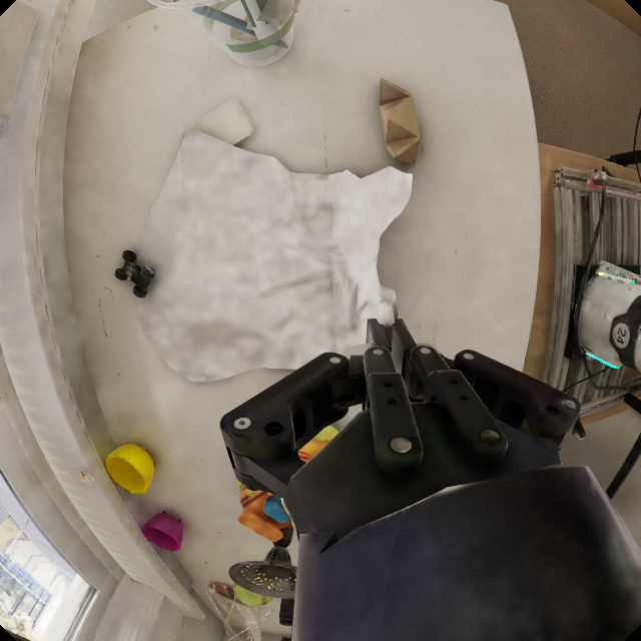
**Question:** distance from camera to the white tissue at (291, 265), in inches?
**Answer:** 8.3in

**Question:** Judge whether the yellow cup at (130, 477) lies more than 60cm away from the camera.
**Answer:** no

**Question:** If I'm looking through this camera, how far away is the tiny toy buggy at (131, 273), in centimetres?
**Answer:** 21.5cm

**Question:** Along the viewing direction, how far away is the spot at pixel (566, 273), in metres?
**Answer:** 0.395m

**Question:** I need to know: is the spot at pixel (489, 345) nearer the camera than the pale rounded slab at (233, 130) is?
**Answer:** no

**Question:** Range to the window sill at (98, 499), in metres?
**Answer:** 0.221m

